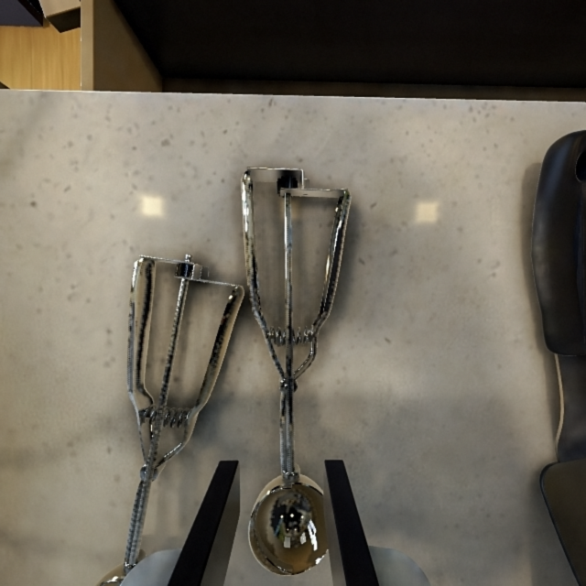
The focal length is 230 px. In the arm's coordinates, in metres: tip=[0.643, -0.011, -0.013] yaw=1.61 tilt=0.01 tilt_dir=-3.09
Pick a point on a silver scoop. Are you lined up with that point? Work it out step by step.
Silver scoop: pixel (287, 524)
Spot straight below the gripper: (284, 426)
Gap right in the picture: about 0.002 m
Gap up in the picture: about -0.059 m
Picture right, in the arm's axes = (cos(yaw), sin(yaw)) = (cos(1.61), sin(1.61)) = (-0.039, 0.999)
Picture up, in the arm's axes = (-sin(yaw), cos(yaw)) = (-0.999, -0.039)
Move = gap right * picture right + gap up * picture up = 0.002 * (-0.039, 0.999) + (-0.059) * (-0.999, -0.039) = (0.059, 0.004) m
Target = tip + move = (0.643, -0.011) + (0.059, 0.004) = (0.702, -0.007) m
Length of the move = sqrt(0.059^2 + 0.004^2) = 0.059 m
Lined up (within 0.02 m)? 0.059 >= 0.02, so no
